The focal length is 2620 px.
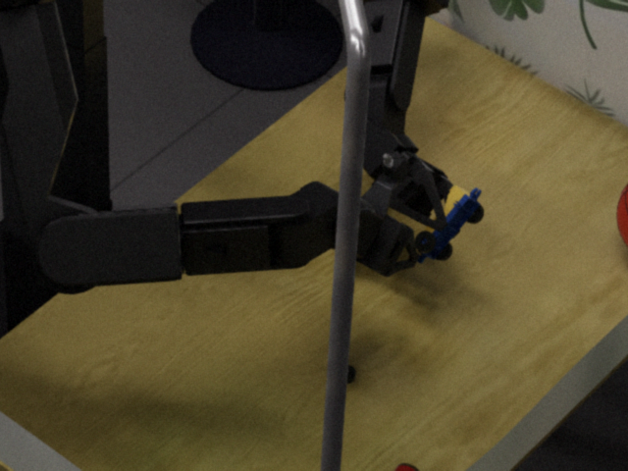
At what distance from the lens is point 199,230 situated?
306.2 cm

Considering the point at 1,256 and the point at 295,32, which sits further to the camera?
the point at 295,32

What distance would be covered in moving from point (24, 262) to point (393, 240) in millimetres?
718

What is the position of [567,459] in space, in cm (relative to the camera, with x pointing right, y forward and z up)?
(40.5, 419.6, -35.8)

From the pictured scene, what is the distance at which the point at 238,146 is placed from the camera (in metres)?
4.68

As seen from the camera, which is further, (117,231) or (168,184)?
(168,184)

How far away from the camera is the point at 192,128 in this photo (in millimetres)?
4709

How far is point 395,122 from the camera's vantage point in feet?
11.17

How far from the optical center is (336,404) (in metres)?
2.50

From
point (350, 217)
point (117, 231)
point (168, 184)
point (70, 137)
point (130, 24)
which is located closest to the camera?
point (350, 217)

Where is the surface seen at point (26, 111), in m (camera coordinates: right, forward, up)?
(-0.333, 3.038, 0.144)

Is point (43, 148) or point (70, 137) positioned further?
point (70, 137)

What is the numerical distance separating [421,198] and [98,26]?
1.623ft

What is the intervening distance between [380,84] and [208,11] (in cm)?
156.1

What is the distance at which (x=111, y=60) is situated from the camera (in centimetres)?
483.0

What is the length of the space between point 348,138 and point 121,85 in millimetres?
2565

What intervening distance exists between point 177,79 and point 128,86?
9.1cm

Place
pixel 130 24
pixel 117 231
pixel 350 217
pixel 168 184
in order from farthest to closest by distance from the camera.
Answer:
pixel 130 24, pixel 168 184, pixel 117 231, pixel 350 217

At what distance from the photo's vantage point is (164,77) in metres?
4.80

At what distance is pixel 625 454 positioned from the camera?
13.806ft

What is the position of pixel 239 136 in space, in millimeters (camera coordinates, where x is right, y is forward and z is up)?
(-133, 4699, 177)

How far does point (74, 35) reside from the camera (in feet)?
11.40

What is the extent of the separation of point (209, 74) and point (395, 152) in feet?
5.42
